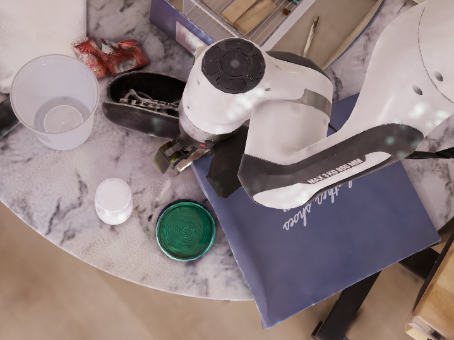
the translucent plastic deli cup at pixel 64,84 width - 13.7 centimeters
